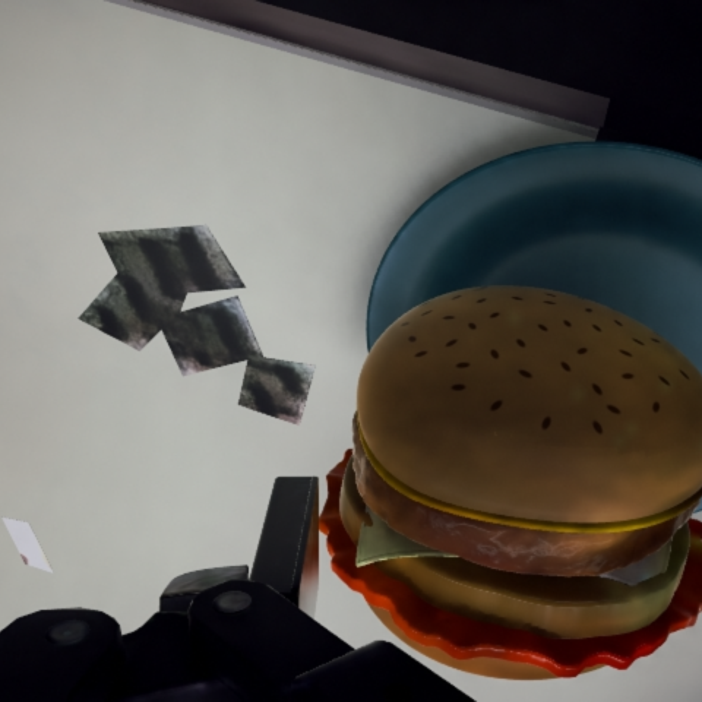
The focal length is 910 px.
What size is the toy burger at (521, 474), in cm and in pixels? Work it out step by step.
Actual span ≈ 7.2 cm
Edges: (500, 678), (542, 288)
Span in the image = √((542 - 500)² + (678 - 288)²) = 392 px
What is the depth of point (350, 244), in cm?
21.7
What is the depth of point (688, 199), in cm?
18.2
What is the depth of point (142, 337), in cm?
24.8
